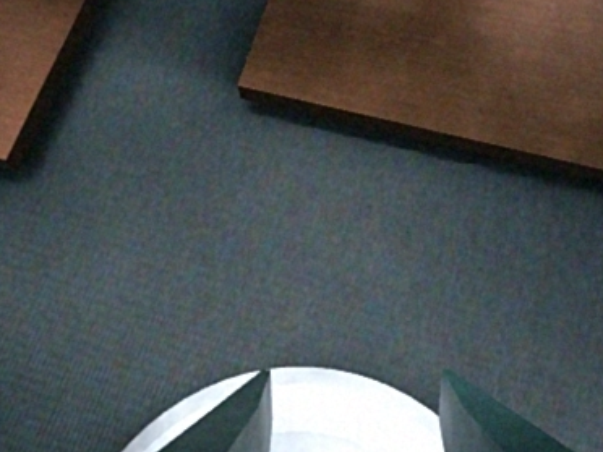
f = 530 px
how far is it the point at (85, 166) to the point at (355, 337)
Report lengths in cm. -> It's about 9.7 cm.
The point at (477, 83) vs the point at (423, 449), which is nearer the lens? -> The point at (423, 449) sits closer.
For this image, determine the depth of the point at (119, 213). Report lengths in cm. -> I'd estimate 16.2 cm.
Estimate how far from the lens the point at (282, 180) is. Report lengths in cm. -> Close to 16.3 cm.
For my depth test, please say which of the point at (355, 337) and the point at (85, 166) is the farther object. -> The point at (85, 166), I'd say.
